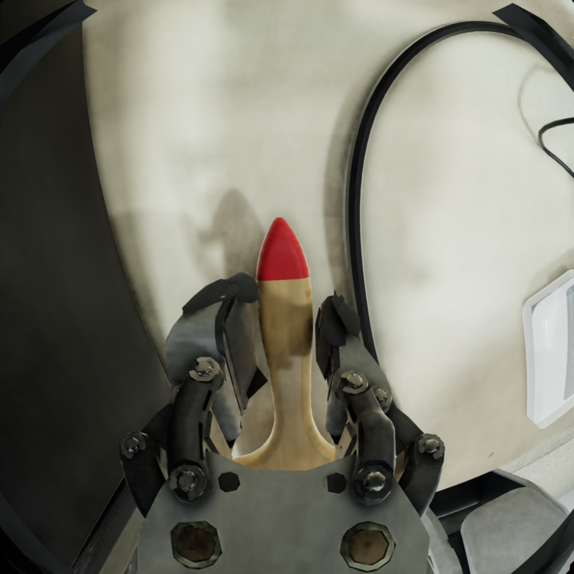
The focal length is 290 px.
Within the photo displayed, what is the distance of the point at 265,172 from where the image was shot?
14.0 cm

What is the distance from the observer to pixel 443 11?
0.102 m

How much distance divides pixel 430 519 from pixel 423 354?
0.453 m

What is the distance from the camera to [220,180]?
14.2cm

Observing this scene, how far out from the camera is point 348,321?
108mm

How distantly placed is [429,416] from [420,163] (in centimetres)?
16.9

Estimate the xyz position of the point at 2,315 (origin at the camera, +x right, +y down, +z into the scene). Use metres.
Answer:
(-0.106, 0.010, 0.072)

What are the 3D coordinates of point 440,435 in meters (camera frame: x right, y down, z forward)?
(0.119, 0.115, 0.186)

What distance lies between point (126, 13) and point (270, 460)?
293 mm

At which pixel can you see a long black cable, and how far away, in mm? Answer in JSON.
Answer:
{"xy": [423, 41], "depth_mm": 103}

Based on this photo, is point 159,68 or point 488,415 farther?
point 488,415

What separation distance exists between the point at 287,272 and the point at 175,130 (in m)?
0.100

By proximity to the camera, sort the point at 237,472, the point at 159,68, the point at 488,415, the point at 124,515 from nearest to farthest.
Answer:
the point at 237,472
the point at 124,515
the point at 159,68
the point at 488,415

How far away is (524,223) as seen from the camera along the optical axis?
0.138m

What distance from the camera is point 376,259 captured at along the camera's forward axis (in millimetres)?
150

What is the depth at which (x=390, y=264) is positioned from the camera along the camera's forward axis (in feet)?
0.494

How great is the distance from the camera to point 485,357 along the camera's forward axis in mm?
165

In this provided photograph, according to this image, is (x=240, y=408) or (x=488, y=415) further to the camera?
(x=488, y=415)
